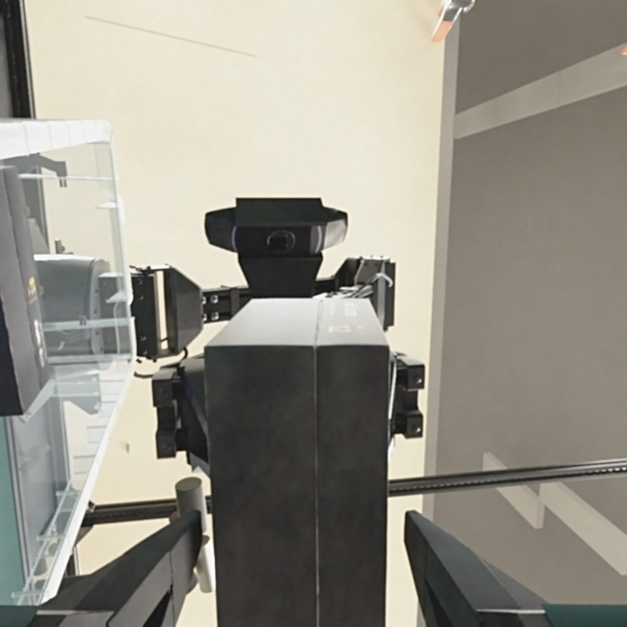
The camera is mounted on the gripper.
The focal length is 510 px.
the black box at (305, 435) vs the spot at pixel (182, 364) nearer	the black box at (305, 435)
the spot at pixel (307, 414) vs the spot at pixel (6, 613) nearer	the spot at pixel (6, 613)
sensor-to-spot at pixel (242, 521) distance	14.5 cm
